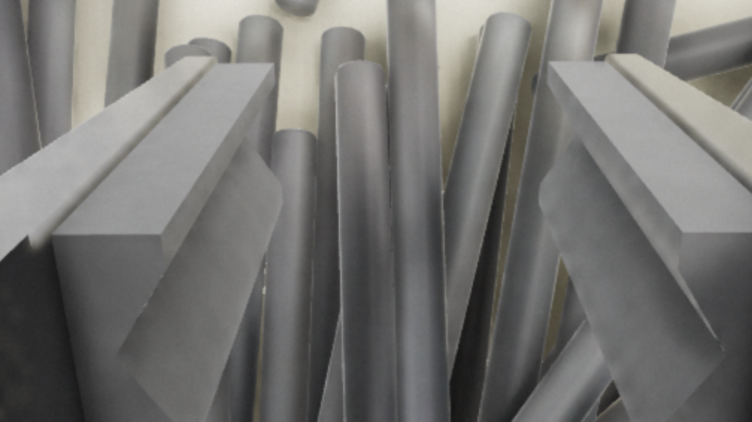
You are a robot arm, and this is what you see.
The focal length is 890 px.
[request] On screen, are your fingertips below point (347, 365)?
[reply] No.
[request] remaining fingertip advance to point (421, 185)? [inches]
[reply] 2.4 inches ahead.
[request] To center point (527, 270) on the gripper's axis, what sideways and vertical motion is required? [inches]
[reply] It's 1.0 inches to the right and 1.7 inches down in the gripper's frame.
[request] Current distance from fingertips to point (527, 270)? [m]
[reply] I'd put it at 0.071 meters.
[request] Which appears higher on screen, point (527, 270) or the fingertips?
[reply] In the photo, the fingertips appear higher than point (527, 270).
